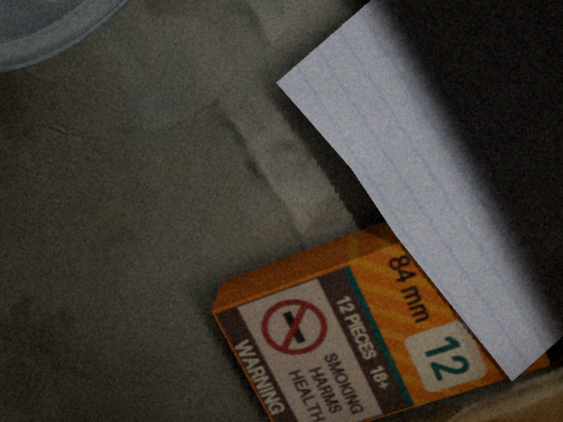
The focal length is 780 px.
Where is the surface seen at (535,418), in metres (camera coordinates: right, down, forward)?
(0.068, 0.055, 0.207)

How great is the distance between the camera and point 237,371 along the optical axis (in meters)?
0.255

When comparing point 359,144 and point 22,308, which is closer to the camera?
point 359,144

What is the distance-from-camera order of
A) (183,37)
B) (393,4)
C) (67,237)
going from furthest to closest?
1. (67,237)
2. (183,37)
3. (393,4)

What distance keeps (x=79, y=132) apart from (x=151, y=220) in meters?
0.034

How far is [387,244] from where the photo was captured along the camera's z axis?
0.213 meters

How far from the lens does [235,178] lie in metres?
0.229

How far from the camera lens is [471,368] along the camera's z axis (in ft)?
0.732

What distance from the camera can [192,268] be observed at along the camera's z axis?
0.795 ft

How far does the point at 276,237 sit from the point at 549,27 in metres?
0.097

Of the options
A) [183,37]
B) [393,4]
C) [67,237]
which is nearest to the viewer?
[393,4]

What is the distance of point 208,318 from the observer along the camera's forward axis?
24.9 cm

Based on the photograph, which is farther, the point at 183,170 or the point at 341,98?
the point at 183,170

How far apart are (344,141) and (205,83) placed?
45mm

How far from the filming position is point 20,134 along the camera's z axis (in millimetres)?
230

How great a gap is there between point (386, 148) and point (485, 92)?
0.094 ft

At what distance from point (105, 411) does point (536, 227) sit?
15.6 centimetres

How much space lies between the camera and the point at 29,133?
23.0cm

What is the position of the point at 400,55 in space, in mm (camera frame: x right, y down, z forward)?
(30, -39, 196)

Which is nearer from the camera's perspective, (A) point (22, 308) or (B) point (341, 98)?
(B) point (341, 98)

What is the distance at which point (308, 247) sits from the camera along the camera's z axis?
0.774ft

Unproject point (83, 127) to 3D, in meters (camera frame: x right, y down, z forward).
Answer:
(-0.058, -0.024, 0.228)
